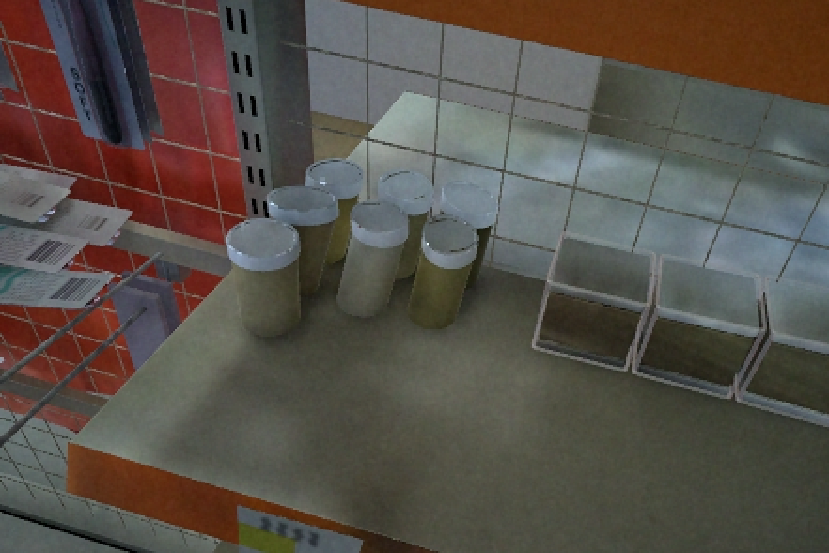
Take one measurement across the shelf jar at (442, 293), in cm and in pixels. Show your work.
True size ≈ 4.1 cm
Endpoints: (413, 285), (462, 300)
Apparent size = sqrt((462 - 413)^2 + (300 - 285)^2) = 51 px
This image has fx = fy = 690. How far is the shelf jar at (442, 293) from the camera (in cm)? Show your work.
Distance from the camera = focal length * true size / apparent size = 690 * 4.1 / 51 = 55.5 cm
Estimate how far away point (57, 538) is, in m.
1.25
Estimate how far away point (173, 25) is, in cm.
60.4
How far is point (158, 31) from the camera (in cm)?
61.1
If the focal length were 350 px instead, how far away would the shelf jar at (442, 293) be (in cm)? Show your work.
Distance from the camera = focal length * true size / apparent size = 350 * 4.1 / 51 = 28.1 cm
